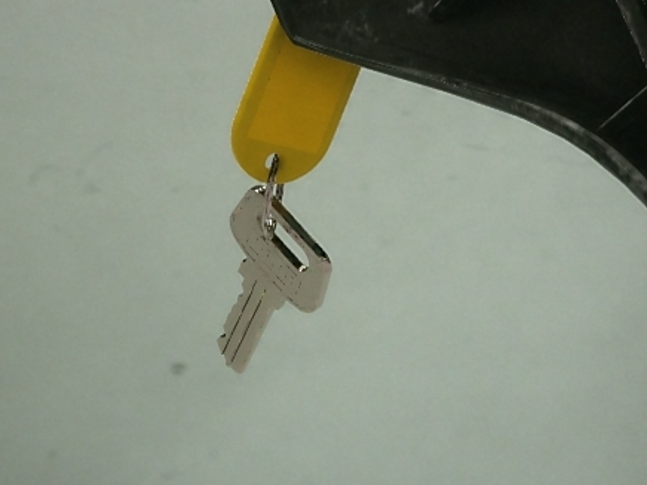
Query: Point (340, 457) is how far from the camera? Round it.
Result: 84 cm
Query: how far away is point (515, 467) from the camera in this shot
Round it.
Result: 84 cm
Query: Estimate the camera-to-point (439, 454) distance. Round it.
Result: 84 cm
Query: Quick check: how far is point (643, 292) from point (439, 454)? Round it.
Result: 8 cm
